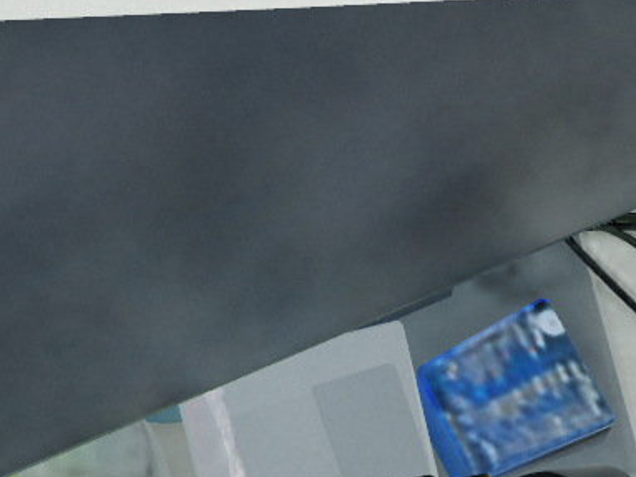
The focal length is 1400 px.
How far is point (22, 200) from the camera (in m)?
0.513
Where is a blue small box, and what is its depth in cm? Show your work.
Position in the image: (489, 386)
Edge pixels: (470, 337), (542, 465)
Span in pixels = √((542 - 470)² + (465 - 337)²) = 147 px
True span ≈ 9.3 cm
Distance from the camera = focal length × true span / span in pixels = 1400 × 9.3 / 147 = 88.6 cm
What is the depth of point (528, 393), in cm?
87.0
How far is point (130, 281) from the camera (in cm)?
60.2
